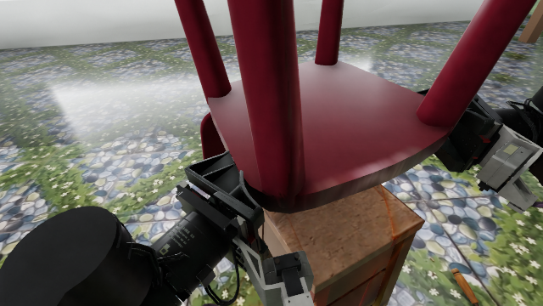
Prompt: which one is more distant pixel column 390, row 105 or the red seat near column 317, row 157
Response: pixel column 390, row 105

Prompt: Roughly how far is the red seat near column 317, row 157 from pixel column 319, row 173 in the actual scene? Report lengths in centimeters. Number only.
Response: 2.5

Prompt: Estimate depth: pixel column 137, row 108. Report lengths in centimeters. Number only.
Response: 150.0

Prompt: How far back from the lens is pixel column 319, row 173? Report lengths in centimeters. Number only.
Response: 25.4

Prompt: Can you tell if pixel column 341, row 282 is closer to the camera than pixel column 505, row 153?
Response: no

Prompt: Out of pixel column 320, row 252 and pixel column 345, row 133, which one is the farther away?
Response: pixel column 320, row 252

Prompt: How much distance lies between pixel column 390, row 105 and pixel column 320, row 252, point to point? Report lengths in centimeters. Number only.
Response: 23.4

